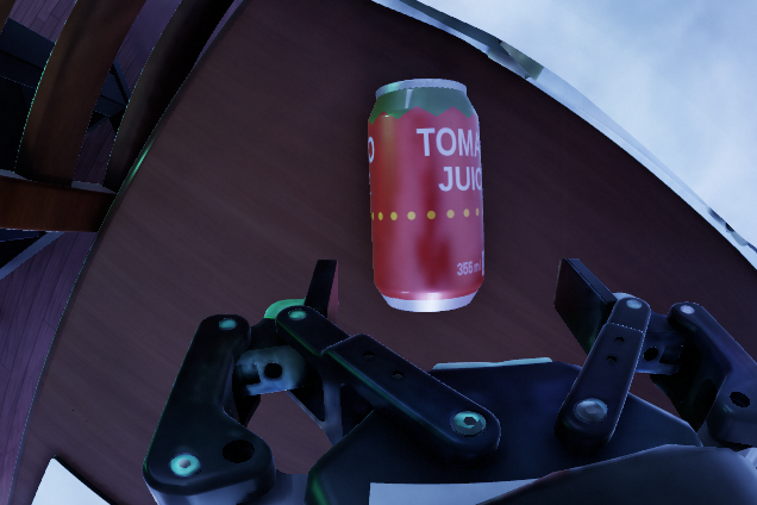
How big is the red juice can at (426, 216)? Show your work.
True span ≈ 12.5 cm
Edge pixels: (421, 78), (430, 311)
Span in the image = √((430 - 421)² + (311 - 78)²) = 233 px
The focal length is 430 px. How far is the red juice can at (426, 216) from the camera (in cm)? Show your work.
Depth = focal length · true span / span in the image = 430 · 12.5 / 233 = 23.1 cm
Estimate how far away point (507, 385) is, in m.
0.09
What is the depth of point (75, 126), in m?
0.25
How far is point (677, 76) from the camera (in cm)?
19.4
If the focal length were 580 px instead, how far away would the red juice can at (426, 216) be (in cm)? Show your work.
Depth = focal length · true span / span in the image = 580 · 12.5 / 233 = 31.1 cm
